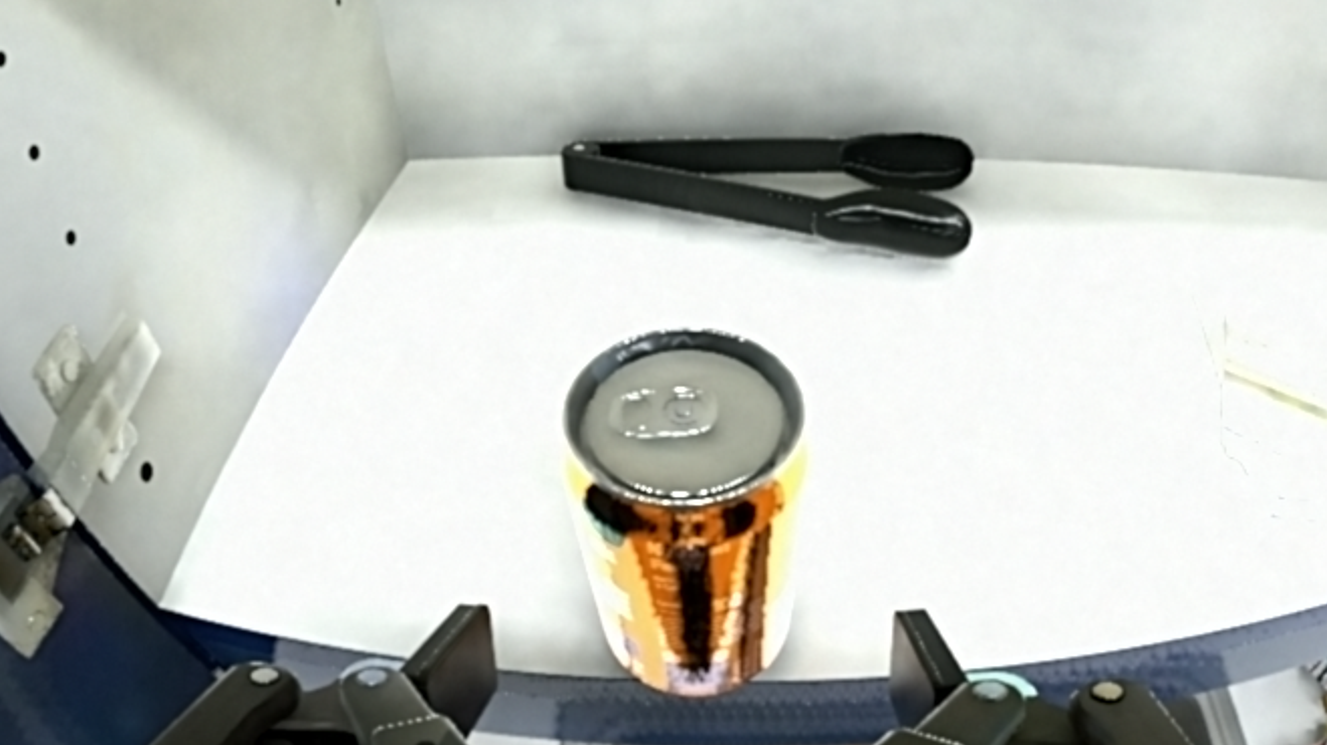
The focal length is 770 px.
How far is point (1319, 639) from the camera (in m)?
0.244
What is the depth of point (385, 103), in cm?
43.7
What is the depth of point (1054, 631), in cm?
22.4
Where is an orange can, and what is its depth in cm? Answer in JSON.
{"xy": [667, 568], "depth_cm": 15.8}
